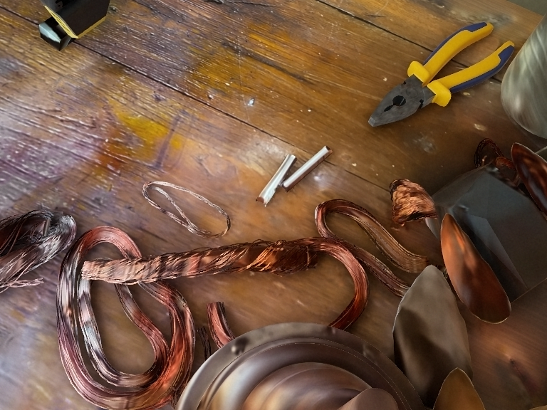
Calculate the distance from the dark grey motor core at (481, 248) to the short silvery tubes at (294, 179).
0.178 meters
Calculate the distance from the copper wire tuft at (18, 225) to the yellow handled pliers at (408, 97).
0.388 meters
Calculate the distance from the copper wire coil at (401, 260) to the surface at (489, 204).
0.090 meters
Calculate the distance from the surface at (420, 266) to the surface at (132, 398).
0.269 meters
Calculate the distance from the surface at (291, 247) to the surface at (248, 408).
0.167 meters
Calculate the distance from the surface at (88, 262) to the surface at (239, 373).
0.152 meters
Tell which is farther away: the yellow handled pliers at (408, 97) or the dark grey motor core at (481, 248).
the yellow handled pliers
